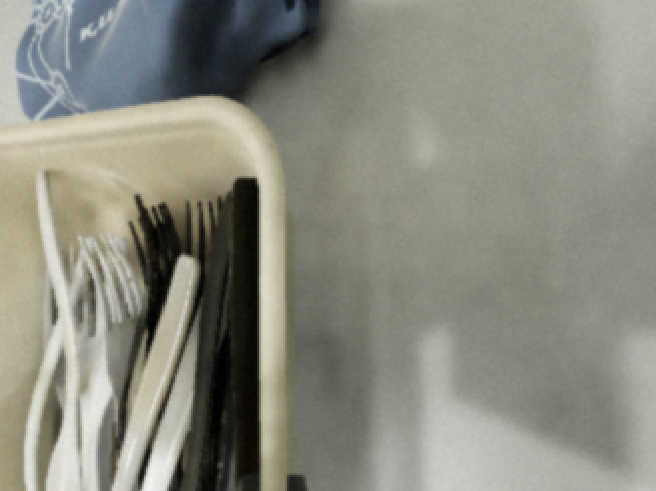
Looking from the camera, how much further away is the white plastic fork at (121, 335) than the black plastic fork at (215, 265)? (in millimetres) Number only.
Answer:
27
Distance of the white plastic spoon at (69, 485) from the lens? (in millimetres) Number only.
Answer:
212
Any idea how far the white plastic spoon at (69, 485) is from the black plastic fork at (215, 265)? (in millimetres) Number only.
Answer:
99
Depth-wise, which is further back, the spot at pixel (9, 235) or the spot at pixel (219, 137)?
Answer:
spot at pixel (9, 235)
